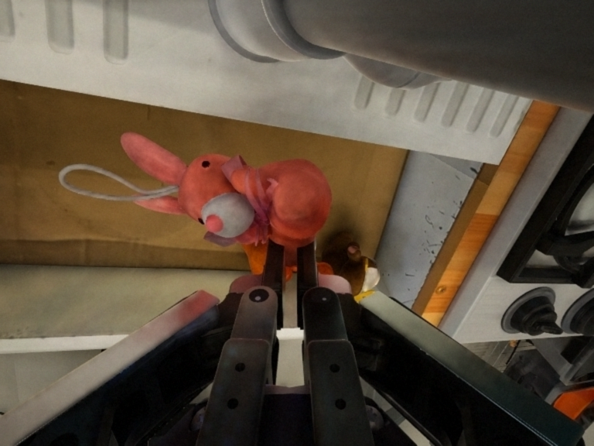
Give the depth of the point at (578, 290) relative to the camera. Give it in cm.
29.4 cm
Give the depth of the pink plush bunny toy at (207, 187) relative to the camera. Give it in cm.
11.8 cm
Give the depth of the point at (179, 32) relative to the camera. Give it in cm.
13.8 cm
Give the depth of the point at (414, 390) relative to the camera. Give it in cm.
10.6 cm
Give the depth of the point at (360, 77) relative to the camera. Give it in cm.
16.7 cm
